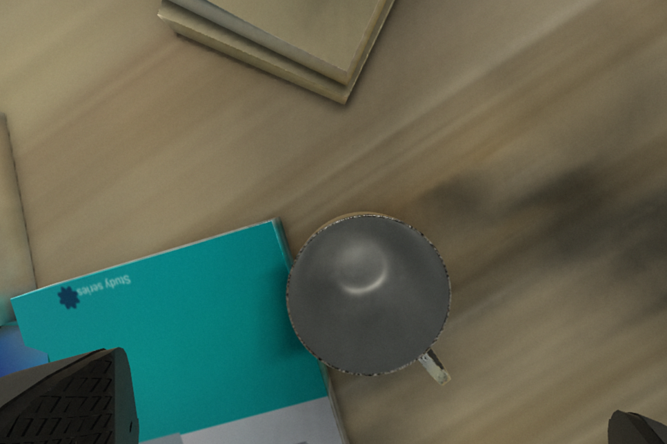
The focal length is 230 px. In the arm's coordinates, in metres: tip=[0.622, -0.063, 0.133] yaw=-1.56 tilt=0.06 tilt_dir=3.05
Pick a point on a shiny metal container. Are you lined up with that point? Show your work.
Shiny metal container: at (363, 287)
Going straight down, the gripper lands at: (350, 274)
Offset right in the image ≈ 0.010 m
Offset up in the image ≈ -0.010 m
Image right, in the arm's axes = (cos(yaw), sin(yaw)) = (cos(-1.56), sin(-1.56)) = (0.011, -1.000)
Image up, in the arm's axes = (-sin(yaw), cos(yaw)) = (1.000, 0.011)
Move = offset right · image right + offset up · image up = 0.010 · (0.011, -1.000) + (-0.010) · (1.000, 0.011) = (-0.010, -0.010) m
Target = tip + move = (0.622, -0.063) + (-0.010, -0.010) = (0.612, -0.073) m
Distance to move = √((-0.010)² + (-0.010)²) = 0.014 m
Lined up (within 0.02 m)? 0.014 < 0.02, so yes
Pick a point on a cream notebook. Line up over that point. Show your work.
Cream notebook: at (195, 27)
Going straight down, the gripper lands at: (350, 274)
Offset right in the image ≈ -0.098 m
Offset up in the image ≈ 0.163 m
Image right, in the arm's axes = (cos(yaw), sin(yaw)) = (cos(-1.56), sin(-1.56)) = (0.011, -1.000)
Image up, in the arm's axes = (-sin(yaw), cos(yaw)) = (1.000, 0.011)
Move = offset right · image right + offset up · image up = -0.098 · (0.011, -1.000) + 0.163 · (1.000, 0.011) = (0.162, 0.100) m
Target = tip + move = (0.622, -0.063) + (0.162, 0.100) = (0.784, 0.037) m
Distance to move = √(0.162² + 0.100²) = 0.190 m
Lined up already (within 0.02 m)? 0.190 ≥ 0.02, so no
